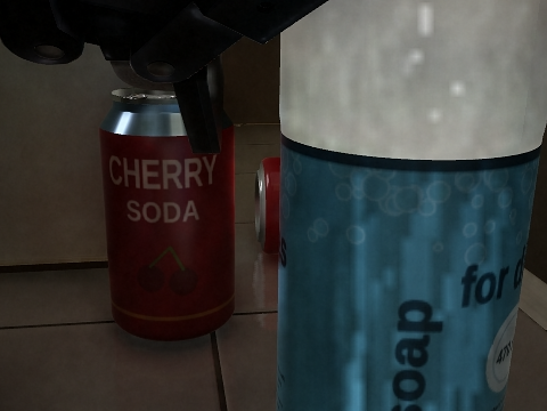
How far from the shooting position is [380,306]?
0.442 ft

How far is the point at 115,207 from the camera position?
29.5 centimetres

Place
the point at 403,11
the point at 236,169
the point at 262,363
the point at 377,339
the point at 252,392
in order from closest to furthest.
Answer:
the point at 403,11, the point at 377,339, the point at 252,392, the point at 262,363, the point at 236,169

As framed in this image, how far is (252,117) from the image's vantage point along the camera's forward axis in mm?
911

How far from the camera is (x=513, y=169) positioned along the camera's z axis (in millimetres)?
130

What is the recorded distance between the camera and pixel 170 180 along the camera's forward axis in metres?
0.283

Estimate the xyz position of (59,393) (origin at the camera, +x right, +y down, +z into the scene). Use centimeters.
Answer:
(-9.4, 8.2, 27.3)

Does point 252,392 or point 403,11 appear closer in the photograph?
point 403,11

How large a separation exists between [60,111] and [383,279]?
0.880ft

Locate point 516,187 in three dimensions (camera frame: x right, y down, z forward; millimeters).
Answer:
(51, -4, 132)

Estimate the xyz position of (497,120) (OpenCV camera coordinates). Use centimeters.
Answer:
(4.3, -1.6, 12.3)

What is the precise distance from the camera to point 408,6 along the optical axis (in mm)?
116

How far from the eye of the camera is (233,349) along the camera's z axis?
12.24 inches

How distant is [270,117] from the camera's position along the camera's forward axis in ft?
3.002

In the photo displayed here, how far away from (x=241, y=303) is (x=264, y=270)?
50mm

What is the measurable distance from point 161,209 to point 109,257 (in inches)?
1.79

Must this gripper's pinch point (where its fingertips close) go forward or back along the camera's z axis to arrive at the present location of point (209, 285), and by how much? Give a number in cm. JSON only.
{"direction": "forward", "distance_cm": 13.7}

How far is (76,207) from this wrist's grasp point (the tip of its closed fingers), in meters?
0.246

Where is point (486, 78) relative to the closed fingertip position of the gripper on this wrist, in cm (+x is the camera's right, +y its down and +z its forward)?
(1.1, -0.6, -5.0)

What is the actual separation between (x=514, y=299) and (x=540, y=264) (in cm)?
101.0

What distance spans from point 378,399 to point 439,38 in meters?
0.078

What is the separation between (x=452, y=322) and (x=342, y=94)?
5.4cm

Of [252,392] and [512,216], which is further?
[252,392]

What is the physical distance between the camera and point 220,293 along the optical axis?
1.030 ft

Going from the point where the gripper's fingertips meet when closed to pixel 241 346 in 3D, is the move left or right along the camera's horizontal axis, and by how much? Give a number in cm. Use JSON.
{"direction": "left", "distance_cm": 4.5}

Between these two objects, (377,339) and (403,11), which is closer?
(403,11)

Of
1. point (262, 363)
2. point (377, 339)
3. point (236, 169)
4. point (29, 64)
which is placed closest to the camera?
point (377, 339)
